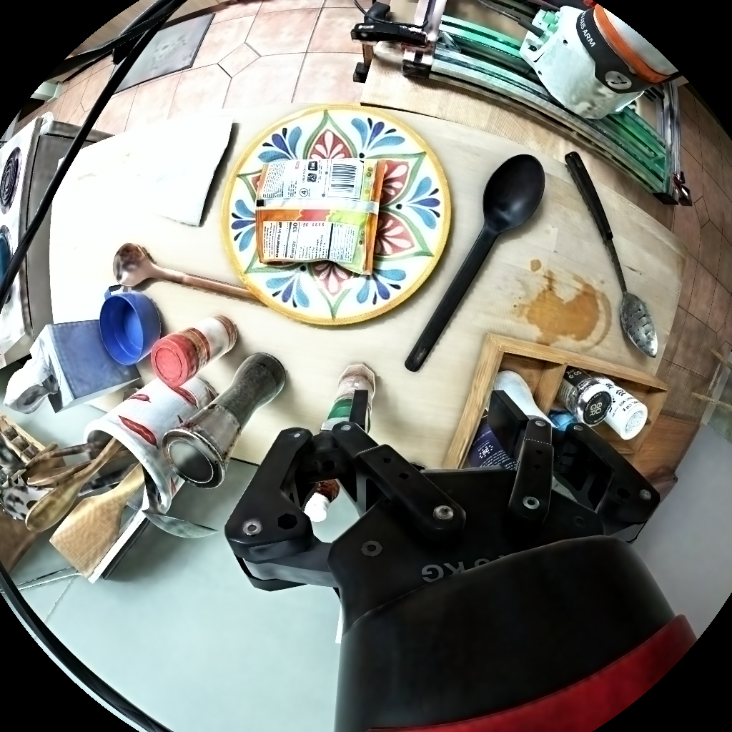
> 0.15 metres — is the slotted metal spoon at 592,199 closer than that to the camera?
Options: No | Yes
No
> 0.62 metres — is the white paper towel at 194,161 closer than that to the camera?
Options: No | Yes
Yes
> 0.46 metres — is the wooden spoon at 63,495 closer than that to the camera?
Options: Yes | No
Yes
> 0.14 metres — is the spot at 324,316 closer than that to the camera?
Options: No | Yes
No
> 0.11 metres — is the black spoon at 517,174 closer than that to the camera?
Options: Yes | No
No
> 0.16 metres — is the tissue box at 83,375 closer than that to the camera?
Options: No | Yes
No
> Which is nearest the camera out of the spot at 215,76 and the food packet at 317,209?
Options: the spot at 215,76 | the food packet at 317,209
the food packet at 317,209
